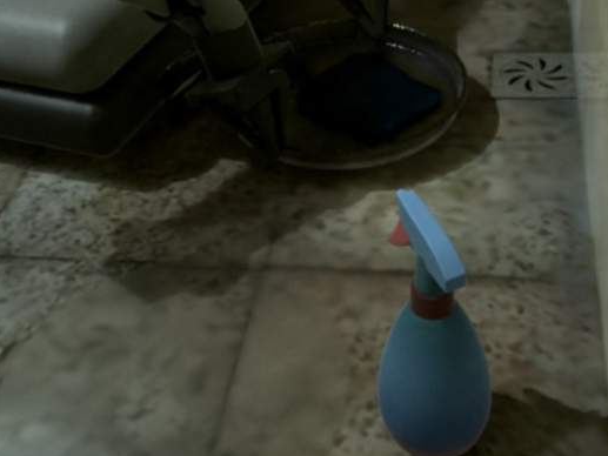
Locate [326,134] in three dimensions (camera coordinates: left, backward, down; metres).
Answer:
(-0.024, -1.020, -0.099)

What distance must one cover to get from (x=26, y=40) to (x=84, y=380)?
346mm

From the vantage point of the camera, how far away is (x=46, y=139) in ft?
3.295

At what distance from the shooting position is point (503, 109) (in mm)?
1079

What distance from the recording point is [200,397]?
79.6cm

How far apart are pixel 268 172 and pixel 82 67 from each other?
0.723ft

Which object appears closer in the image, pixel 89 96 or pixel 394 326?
pixel 394 326

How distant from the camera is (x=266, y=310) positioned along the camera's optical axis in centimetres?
86.5

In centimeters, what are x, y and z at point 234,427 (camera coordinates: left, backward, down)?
(5.5, -76.9, 15.8)

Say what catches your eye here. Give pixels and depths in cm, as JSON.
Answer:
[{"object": "light blue spray bottle", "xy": [427, 422], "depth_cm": 68.8}, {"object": "blue cloth", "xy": [346, 99], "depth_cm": 105.6}, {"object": "floor drain grate", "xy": [542, 80], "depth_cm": 111.4}]

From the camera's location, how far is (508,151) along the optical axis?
1.017 meters

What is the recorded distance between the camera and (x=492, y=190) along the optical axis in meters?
0.964

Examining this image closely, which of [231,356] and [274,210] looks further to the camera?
[274,210]

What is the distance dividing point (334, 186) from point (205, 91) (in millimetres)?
171

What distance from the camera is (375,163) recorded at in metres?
0.975

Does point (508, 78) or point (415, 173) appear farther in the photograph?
point (508, 78)

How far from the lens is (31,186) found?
1.045m

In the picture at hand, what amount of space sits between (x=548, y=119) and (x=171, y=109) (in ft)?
1.410
